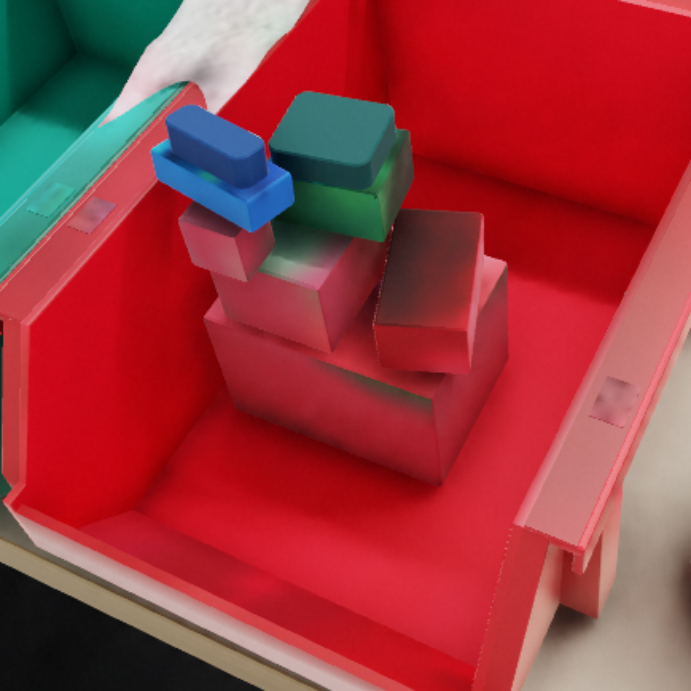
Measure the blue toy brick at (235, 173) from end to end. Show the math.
Actual size ~ 2.8 cm
Edges: (167, 134), (290, 205)
Size in pixels = sqrt((290 - 167)**2 + (205 - 134)**2) = 142 px
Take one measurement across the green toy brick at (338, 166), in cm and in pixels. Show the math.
Actual size ~ 2.8 cm
Edges: (326, 230), (353, 98)
Size in pixels = sqrt((353 - 326)**2 + (230 - 98)**2) = 135 px
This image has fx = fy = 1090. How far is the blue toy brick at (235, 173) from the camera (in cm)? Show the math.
Distance = focal length * actual size / size in pixels = 1090 * 2.8 / 142 = 21.5 cm
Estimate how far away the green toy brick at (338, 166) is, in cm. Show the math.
Distance = focal length * actual size / size in pixels = 1090 * 2.8 / 135 = 22.6 cm
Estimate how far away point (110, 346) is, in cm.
23.0
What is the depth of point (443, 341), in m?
0.223
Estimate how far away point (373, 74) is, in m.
0.303
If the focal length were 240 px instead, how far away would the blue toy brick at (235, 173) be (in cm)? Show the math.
Distance = focal length * actual size / size in pixels = 240 * 2.8 / 142 = 4.7 cm
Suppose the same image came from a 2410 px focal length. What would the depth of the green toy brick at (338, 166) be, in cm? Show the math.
Distance = focal length * actual size / size in pixels = 2410 * 2.8 / 135 = 50.0 cm
